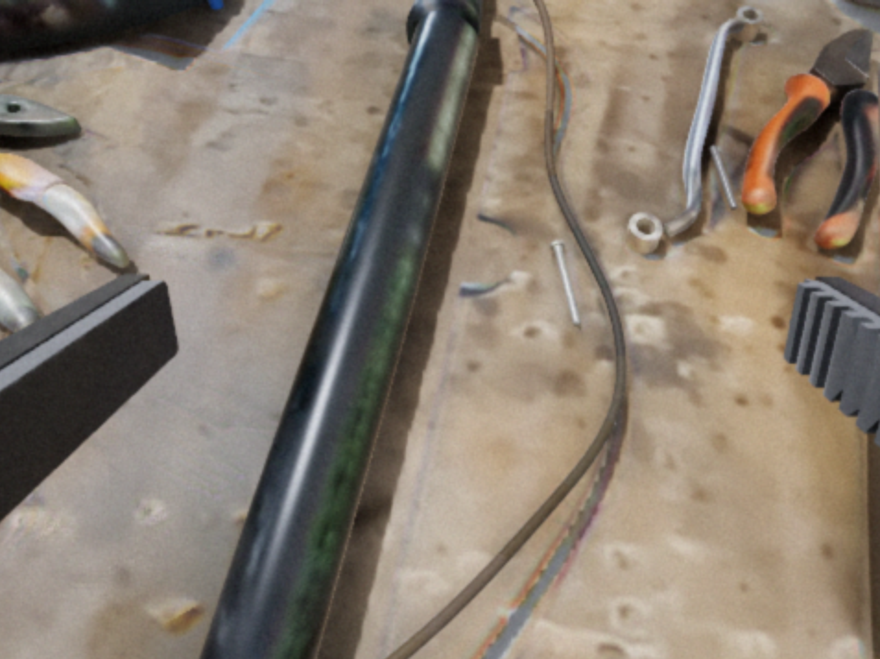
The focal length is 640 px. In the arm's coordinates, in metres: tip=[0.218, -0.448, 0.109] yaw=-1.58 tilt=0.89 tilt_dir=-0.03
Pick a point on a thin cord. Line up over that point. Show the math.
Thin cord: at (401, 650)
Where the gripper would land: (468, 538)
Gap right in the image ~ -0.021 m
Gap up in the image ~ -0.039 m
Image right, in the arm's axes = (cos(yaw), sin(yaw)) = (cos(-1.58), sin(-1.58)) = (-0.009, -1.000)
Image up, in the arm's axes = (-sin(yaw), cos(yaw)) = (1.000, -0.009)
Move = gap right * image right + gap up * image up = -0.021 * (-0.009, -1.000) + (-0.039) * (1.000, -0.009) = (-0.039, 0.021) m
New position = tip + move = (0.218, -0.448) + (-0.039, 0.021) = (0.179, -0.427) m
Distance to move = sqrt((-0.039)**2 + 0.021**2) = 0.044 m
Lined up before the move (within 0.02 m)? 0.044 >= 0.02, so no
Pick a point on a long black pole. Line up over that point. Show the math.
Long black pole: at (262, 582)
Where the gripper would land: (468, 538)
Gap right in the image ~ -0.064 m
Gap up in the image ~ -0.020 m
Image right, in the arm's axes = (cos(yaw), sin(yaw)) = (cos(-1.58), sin(-1.58)) = (-0.009, -1.000)
Image up, in the arm's axes = (-sin(yaw), cos(yaw)) = (1.000, -0.009)
Move = gap right * image right + gap up * image up = -0.064 * (-0.009, -1.000) + (-0.020) * (1.000, -0.009) = (-0.019, 0.064) m
New position = tip + move = (0.218, -0.448) + (-0.019, 0.064) = (0.199, -0.384) m
Distance to move = sqrt((-0.019)**2 + 0.064**2) = 0.067 m
Lined up before the move (within 0.02 m)? 0.067 >= 0.02, so no
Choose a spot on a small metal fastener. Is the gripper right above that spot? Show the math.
Small metal fastener: at (574, 312)
Where the gripper would land: (468, 538)
Gap right in the image ~ 0.046 m
Gap up in the image ~ 0.096 m
Image right, in the arm's axes = (cos(yaw), sin(yaw)) = (cos(-1.58), sin(-1.58)) = (-0.009, -1.000)
Image up, in the arm's axes = (-sin(yaw), cos(yaw)) = (1.000, -0.009)
Move = gap right * image right + gap up * image up = 0.046 * (-0.009, -1.000) + 0.096 * (1.000, -0.009) = (0.096, -0.047) m
New position = tip + move = (0.218, -0.448) + (0.096, -0.047) = (0.314, -0.495) m
Distance to move = sqrt(0.096**2 + (-0.047)**2) = 0.107 m
Lined up (within 0.02 m)? 0.107 >= 0.02, so no
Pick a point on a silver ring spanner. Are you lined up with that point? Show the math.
Silver ring spanner: at (748, 24)
Where the gripper would land: (468, 538)
Gap right in the image ~ 0.161 m
Gap up in the image ~ 0.288 m
Image right, in the arm's axes = (cos(yaw), sin(yaw)) = (cos(-1.58), sin(-1.58)) = (-0.009, -1.000)
Image up, in the arm's axes = (-sin(yaw), cos(yaw)) = (1.000, -0.009)
Move = gap right * image right + gap up * image up = 0.161 * (-0.009, -1.000) + 0.288 * (1.000, -0.009) = (0.287, -0.164) m
New position = tip + move = (0.218, -0.448) + (0.287, -0.164) = (0.505, -0.612) m
Distance to move = sqrt(0.287**2 + (-0.164)**2) = 0.331 m
Lined up (within 0.02 m)? 0.331 >= 0.02, so no
